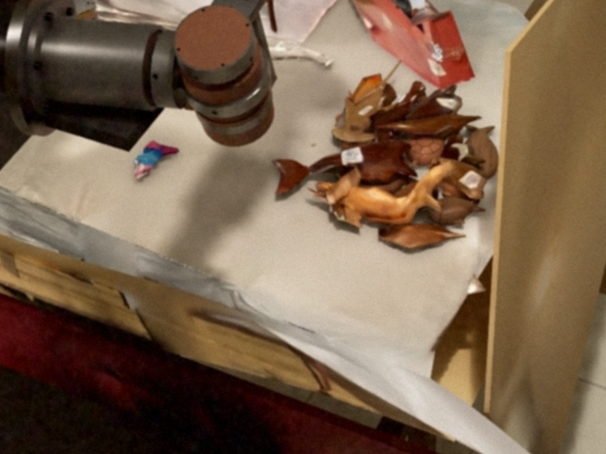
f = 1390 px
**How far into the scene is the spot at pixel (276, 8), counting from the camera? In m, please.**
2.35

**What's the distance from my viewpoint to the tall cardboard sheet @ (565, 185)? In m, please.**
1.97

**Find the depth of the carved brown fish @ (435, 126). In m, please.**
2.06

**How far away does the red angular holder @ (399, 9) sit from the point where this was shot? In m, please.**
2.24

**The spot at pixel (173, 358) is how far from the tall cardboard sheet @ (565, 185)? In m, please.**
0.70

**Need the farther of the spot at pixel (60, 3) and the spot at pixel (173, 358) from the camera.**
spot at pixel (173, 358)

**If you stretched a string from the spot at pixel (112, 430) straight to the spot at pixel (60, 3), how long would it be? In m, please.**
0.98

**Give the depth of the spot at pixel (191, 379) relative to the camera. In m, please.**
2.27

